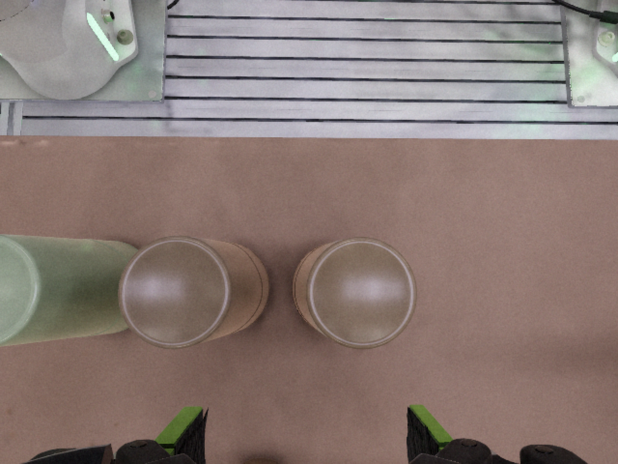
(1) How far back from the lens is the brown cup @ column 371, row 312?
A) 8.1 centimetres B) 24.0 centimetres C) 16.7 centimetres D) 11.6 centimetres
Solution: B
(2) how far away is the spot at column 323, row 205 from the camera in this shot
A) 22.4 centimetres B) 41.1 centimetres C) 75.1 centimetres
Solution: B
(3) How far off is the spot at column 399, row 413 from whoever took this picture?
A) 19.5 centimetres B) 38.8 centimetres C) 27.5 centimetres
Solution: B
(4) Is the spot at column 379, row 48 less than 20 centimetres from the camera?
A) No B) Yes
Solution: A
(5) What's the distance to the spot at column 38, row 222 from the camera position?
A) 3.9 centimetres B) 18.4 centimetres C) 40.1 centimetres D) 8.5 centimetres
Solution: C
